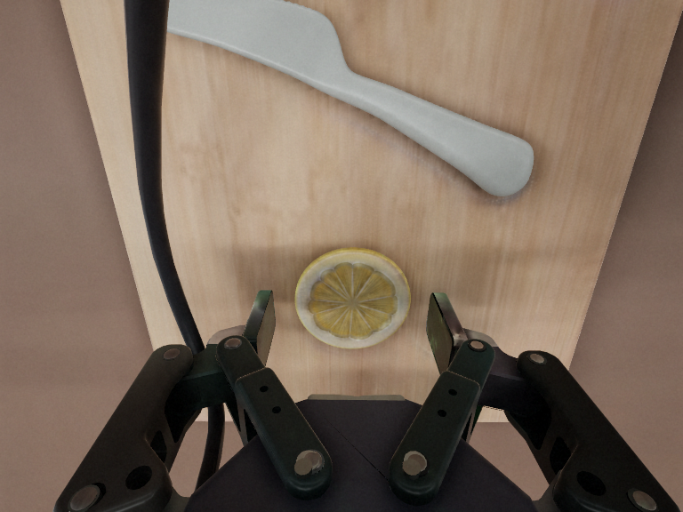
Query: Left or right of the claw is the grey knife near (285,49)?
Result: Left.
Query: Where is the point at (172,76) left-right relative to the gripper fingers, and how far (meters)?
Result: Left by 0.073 meters.
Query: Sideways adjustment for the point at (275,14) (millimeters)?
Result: Left by 29 millimeters.
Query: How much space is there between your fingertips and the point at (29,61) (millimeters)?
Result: ~182 millimeters.
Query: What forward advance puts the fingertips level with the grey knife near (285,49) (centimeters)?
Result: ~0.7 centimeters.
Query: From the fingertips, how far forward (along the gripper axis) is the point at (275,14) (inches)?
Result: ~0.3 inches.
